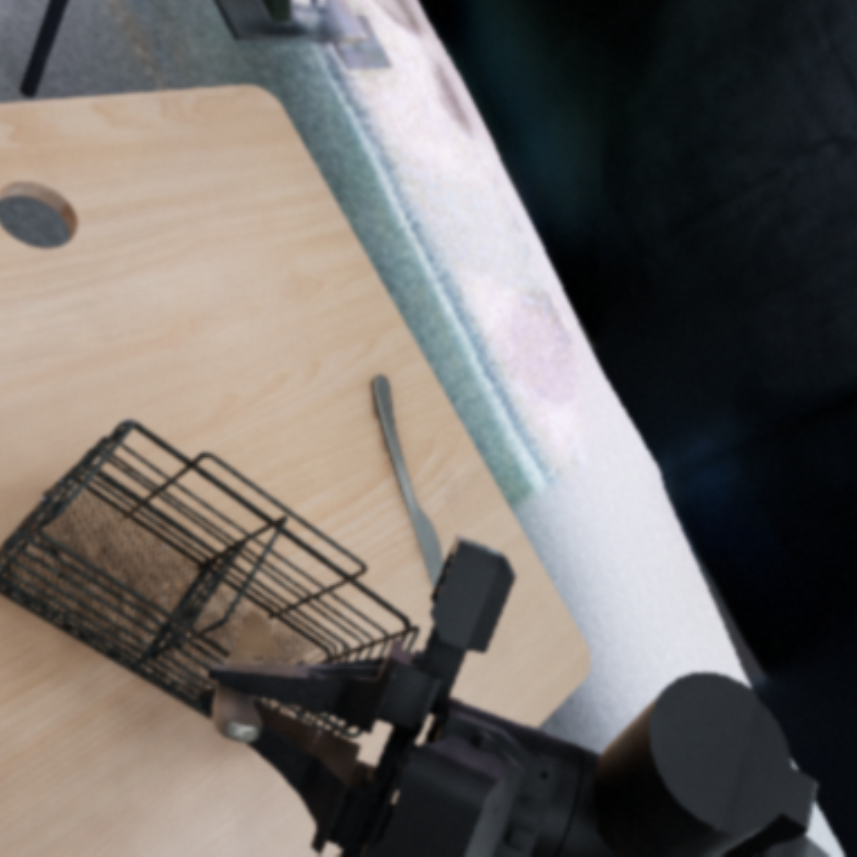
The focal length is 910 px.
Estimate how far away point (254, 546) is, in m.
0.644
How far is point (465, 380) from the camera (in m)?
1.696
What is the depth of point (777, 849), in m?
0.385
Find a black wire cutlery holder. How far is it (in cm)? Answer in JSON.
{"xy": [25, 528], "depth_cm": 44.6}
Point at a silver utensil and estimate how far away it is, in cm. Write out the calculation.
Location: (243, 719)
Edges: (213, 707), (262, 723)
Size in the image = sqrt((262 - 213)^2 + (723 - 707)^2) = 52 px
Real size: about 1.9 cm
Depth = focal length * real size / size in the image = 910 * 1.9 / 52 = 33.2 cm
